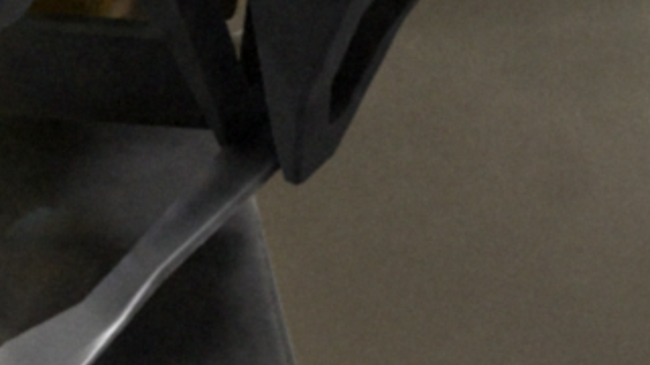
Prompt: How long would a straight line from the spot at pixel (177, 254) to the spot at pixel (167, 69) be?
[1] 111 mm
[2] 33 mm
[3] 61 mm
Response: [1]

Prompt: How long would a straight line from the spot at pixel (214, 120) to the spot at pixel (305, 47) be?
[1] 37 mm
[2] 51 mm
[3] 72 mm
Response: [2]

Prompt: How long would a straight line from the spot at pixel (185, 61) to the spot at pixel (317, 11) be?
[1] 51 mm
[2] 32 mm
[3] 20 mm
Response: [1]

Prompt: Is the gap between the camera and the spot at pixel (185, 61) smaller than 700 mm?
[1] Yes
[2] No
Response: [1]

